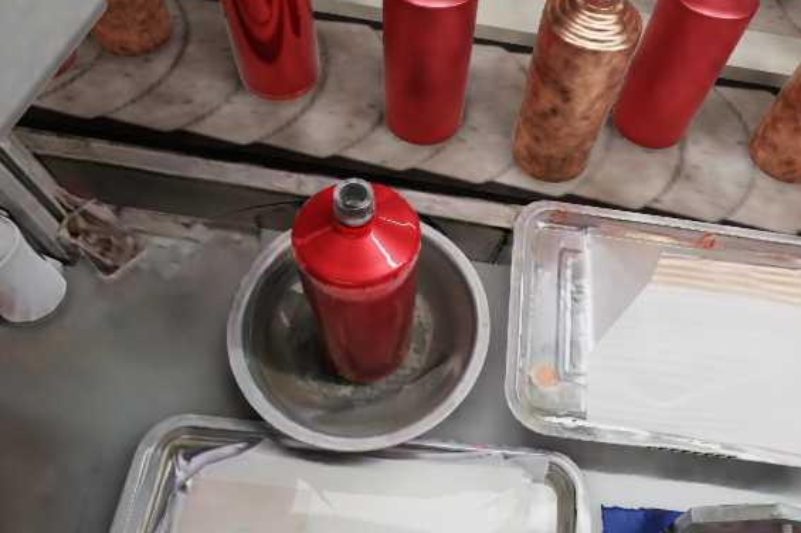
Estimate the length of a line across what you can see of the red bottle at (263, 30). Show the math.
True span ≈ 7.8 cm
Endpoints: (229, 35), (314, 25)
Span in the image = √((314 − 229)² + (35 − 25)²) = 86 px
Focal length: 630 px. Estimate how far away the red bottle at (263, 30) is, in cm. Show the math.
Distance = focal length × true span ÷ span in the image = 630 × 7.8 ÷ 86 = 57.1 cm
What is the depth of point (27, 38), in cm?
17.4
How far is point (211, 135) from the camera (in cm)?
60.9
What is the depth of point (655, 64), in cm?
56.9
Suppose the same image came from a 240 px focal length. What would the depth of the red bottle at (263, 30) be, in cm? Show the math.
Distance = focal length × true span ÷ span in the image = 240 × 7.8 ÷ 86 = 21.8 cm
